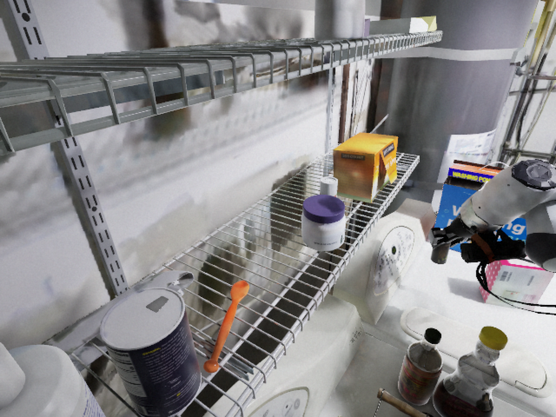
the clear bottle at pixel <471, 373> z distance from camera: 57 cm
camera-to-dark blue canister at pixel <164, 340> distance: 31 cm
estimated depth of the white jar at pixel <334, 231>: 62 cm
